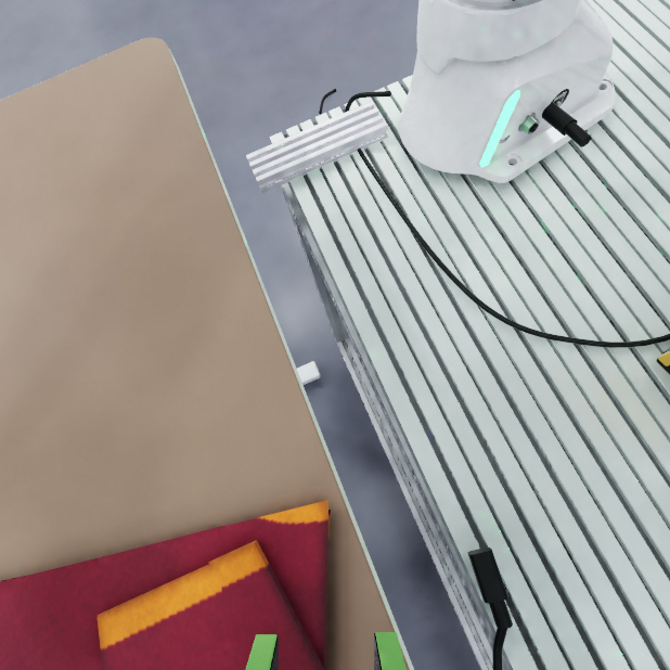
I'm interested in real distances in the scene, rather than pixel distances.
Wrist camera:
the point at (205, 575) distance from the point at (651, 537):
33.5 cm.
the point at (335, 311) distance from the point at (620, 288):
62.1 cm.
sensor-to-point at (205, 575) distance:
19.2 cm.
the point at (242, 533) depth estimate:
20.2 cm.
camera-nearest of the point at (335, 311) and the point at (620, 288):
The point at (620, 288).
the point at (222, 336) camera range:
25.8 cm.
sensor-to-point at (651, 537) distance:
28.3 cm.
